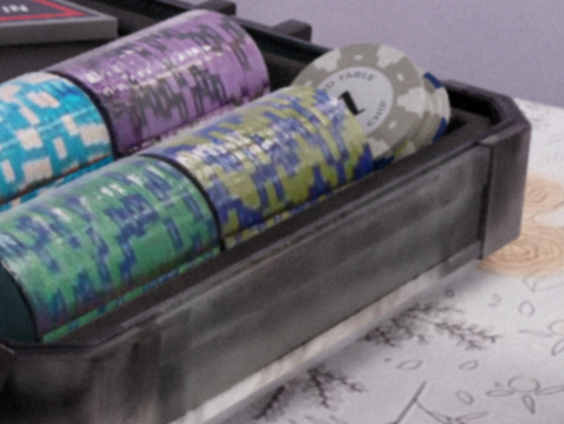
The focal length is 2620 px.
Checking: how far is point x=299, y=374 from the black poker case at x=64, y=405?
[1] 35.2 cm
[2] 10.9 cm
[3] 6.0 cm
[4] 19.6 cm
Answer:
[2]
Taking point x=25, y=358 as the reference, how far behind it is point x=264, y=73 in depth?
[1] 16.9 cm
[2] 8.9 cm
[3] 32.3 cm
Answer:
[1]
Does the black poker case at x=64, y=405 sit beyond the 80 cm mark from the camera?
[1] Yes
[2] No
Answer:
[2]
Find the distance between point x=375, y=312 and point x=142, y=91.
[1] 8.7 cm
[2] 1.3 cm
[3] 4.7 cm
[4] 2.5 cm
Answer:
[1]
